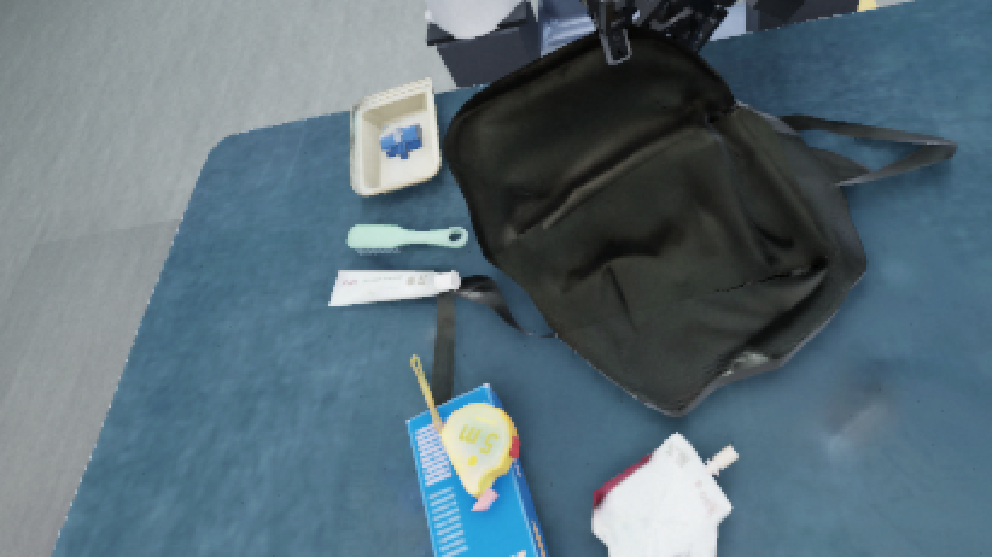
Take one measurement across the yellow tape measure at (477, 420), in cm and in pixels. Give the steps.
True size ≈ 6.2 cm
Edges: (442, 436), (501, 410)
Size in the image = sqrt((501 - 442)^2 + (436 - 410)^2) = 64 px
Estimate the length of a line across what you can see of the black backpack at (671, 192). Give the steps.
True size ≈ 39.4 cm
Edges: (496, 82), (844, 301)
Size in the image = sqrt((844 - 496)^2 + (301 - 82)^2) = 411 px
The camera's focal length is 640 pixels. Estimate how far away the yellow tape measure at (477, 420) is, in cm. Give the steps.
Distance from the camera = focal length * true size / size in the image = 640 * 6.2 / 64 = 62.0 cm
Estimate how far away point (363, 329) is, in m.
0.809
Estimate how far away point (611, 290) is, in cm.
67.4
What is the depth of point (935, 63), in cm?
75.3
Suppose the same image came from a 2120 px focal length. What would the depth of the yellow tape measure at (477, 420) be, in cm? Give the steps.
Distance from the camera = focal length * true size / size in the image = 2120 * 6.2 / 64 = 205.4 cm
